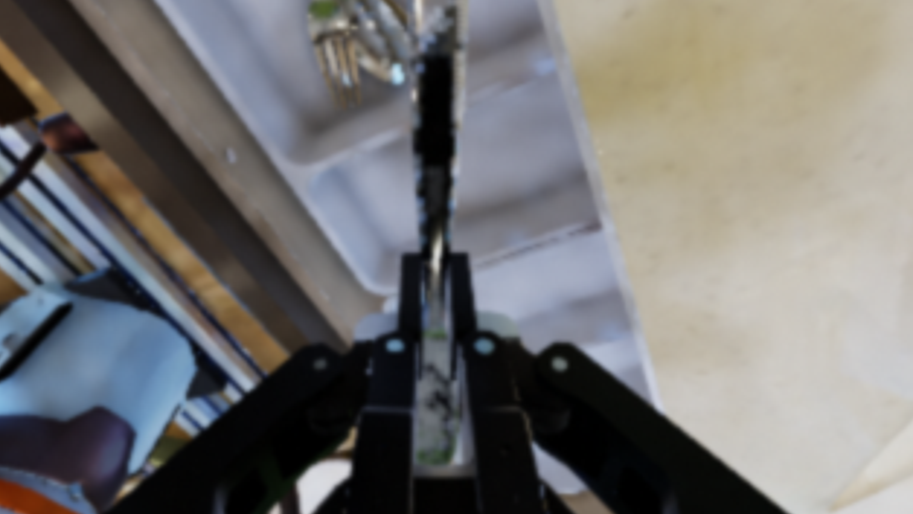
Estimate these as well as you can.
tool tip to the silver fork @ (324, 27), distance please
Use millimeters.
204 millimeters

